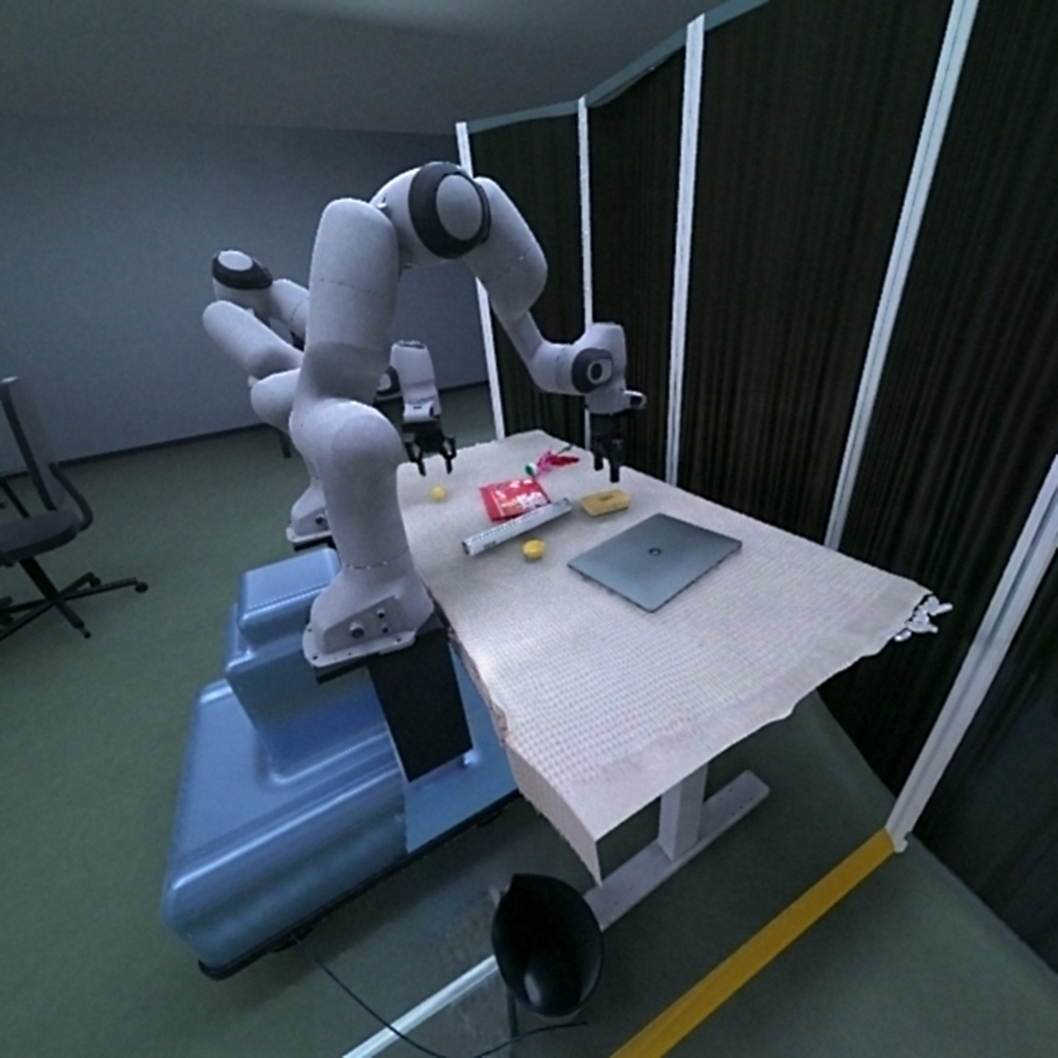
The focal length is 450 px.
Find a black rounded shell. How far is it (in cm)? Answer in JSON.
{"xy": [552, 929], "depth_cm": 93.3}
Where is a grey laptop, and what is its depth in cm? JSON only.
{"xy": [662, 548], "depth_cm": 91.2}
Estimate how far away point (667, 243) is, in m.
1.303
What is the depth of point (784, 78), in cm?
96.4
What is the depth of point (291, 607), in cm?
85.3
